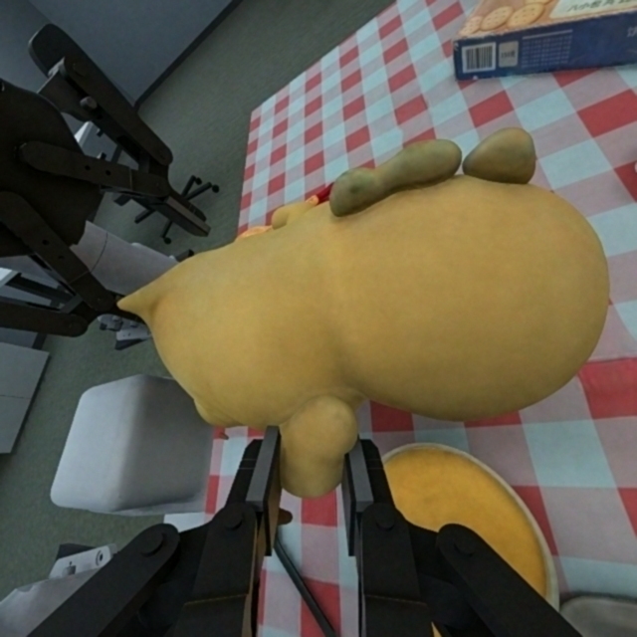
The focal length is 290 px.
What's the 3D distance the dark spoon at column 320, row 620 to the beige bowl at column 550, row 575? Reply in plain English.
Just about 19.0 centimeters.
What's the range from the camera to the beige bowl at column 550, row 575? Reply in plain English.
Roughly 14.8 centimeters.
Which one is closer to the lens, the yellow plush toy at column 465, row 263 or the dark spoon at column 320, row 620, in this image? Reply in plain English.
The yellow plush toy, it seems.
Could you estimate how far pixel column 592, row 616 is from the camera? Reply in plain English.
Pixel column 592, row 616 sits about 16.1 centimeters away.
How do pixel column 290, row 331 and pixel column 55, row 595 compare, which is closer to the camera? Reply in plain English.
Pixel column 290, row 331 is closer.
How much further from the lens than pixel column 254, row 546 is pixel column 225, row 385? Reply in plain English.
My estimate is 3.9 centimeters.
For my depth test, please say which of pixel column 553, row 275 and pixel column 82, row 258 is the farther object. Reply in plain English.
It's pixel column 82, row 258.
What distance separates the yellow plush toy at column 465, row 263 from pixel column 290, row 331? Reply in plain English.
About 6.0 centimeters apart.
